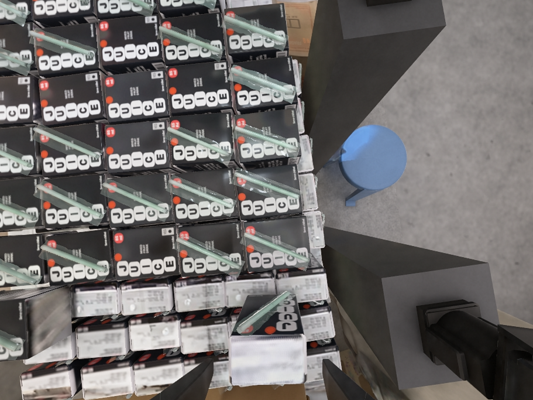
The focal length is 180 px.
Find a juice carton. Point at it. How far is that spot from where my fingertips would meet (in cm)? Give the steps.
Where the fingertips would meet: at (267, 363), depth ≈ 11.8 cm
Juice carton: at (277, 324), depth ≈ 12.6 cm
Ahead = object depth - fingertip depth = 12.6 - 11.8 = 0.8 cm
Right of the fingertips ≈ 0.6 cm
Down from the fingertips ≈ -2.1 cm
Total distance = √(ahead² + right² + down²) = √(0.8² + 0.6² + (-2.1)²) = 2.3 cm
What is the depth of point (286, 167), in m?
0.175
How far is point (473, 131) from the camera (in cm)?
120.2
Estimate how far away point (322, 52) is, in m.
0.332
